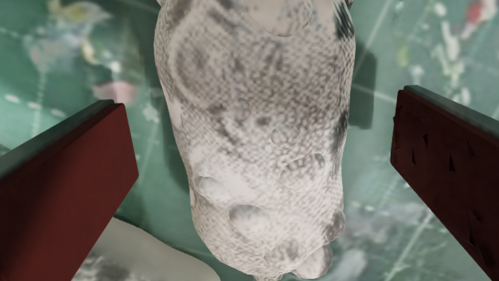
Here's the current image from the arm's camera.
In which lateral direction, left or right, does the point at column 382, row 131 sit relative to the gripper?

Right

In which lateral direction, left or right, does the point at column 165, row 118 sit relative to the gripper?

Left

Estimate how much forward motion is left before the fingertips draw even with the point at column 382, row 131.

About 0.5 in

